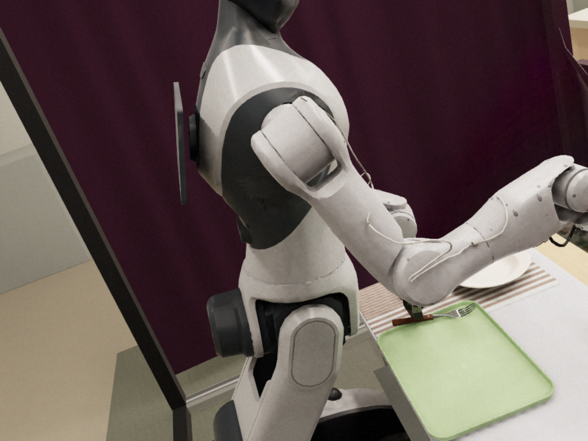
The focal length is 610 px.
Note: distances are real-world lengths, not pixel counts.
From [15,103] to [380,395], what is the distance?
4.703 feet

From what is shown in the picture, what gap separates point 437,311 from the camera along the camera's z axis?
148.9cm

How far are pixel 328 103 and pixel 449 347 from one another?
0.65 meters

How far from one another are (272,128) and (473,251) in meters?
0.38

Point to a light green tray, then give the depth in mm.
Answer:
(493, 370), 1270 mm

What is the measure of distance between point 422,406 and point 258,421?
0.35 m

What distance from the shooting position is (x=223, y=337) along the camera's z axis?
127.3cm

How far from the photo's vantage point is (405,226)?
4.314ft

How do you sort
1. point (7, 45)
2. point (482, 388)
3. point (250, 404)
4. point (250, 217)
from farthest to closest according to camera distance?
1. point (7, 45)
2. point (250, 404)
3. point (482, 388)
4. point (250, 217)

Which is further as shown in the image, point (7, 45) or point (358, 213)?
point (7, 45)

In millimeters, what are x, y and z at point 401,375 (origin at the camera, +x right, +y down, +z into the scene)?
(237, 343, 1344)

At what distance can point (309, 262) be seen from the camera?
3.940 ft

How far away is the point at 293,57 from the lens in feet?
3.58

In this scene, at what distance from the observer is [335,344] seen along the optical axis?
127.2cm

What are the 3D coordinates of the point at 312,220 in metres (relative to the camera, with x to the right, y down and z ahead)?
(0.036, -0.001, 1.162)

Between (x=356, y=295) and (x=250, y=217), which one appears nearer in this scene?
(x=250, y=217)

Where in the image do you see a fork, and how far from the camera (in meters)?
(401, 321), 1.481 meters

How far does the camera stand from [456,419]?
3.886 feet

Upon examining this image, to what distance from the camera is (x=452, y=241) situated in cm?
99.6
